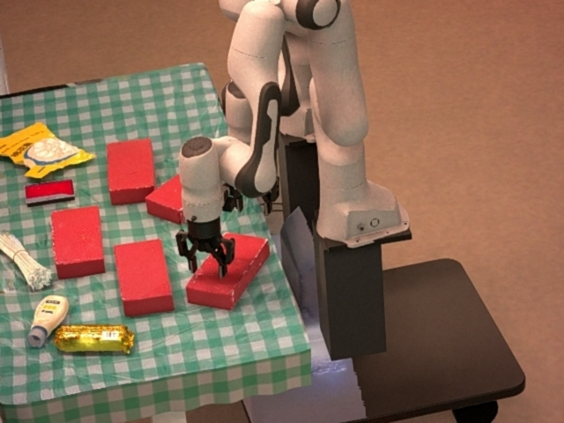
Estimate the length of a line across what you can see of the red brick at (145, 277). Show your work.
Physical size ≈ 11.4 cm
Opposite edges: (119, 281), (168, 274)
Apparent size = √((168 − 119)² + (281 − 274)²) = 49 px
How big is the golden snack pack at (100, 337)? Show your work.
Physical size ≈ 17.3 cm
Opposite edges: (54, 336), (132, 339)
Apparent size = √((132 − 54)² + (339 − 336)²) = 78 px
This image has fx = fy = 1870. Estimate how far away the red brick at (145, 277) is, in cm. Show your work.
Distance from the camera = focal length × physical size ÷ apparent size = 1870 × 11.4 ÷ 49 = 435.1 cm
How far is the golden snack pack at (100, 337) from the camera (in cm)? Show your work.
Distance from the camera = focal length × physical size ÷ apparent size = 1870 × 17.3 ÷ 78 = 414.8 cm
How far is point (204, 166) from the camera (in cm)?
406.3
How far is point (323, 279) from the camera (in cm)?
450.1
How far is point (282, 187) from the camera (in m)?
5.033
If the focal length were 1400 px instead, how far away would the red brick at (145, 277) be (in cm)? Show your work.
Distance from the camera = focal length × physical size ÷ apparent size = 1400 × 11.4 ÷ 49 = 325.7 cm
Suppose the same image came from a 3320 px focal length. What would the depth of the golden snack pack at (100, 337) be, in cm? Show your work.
Distance from the camera = focal length × physical size ÷ apparent size = 3320 × 17.3 ÷ 78 = 736.4 cm
